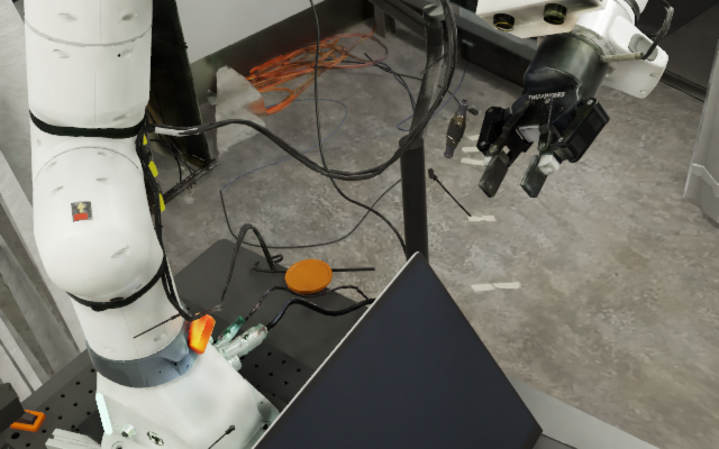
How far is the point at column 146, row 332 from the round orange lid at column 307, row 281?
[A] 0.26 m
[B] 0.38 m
B
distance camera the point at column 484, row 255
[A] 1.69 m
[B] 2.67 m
B
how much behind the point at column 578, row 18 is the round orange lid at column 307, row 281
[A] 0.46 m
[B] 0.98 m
A
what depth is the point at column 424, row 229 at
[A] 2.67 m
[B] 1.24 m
B
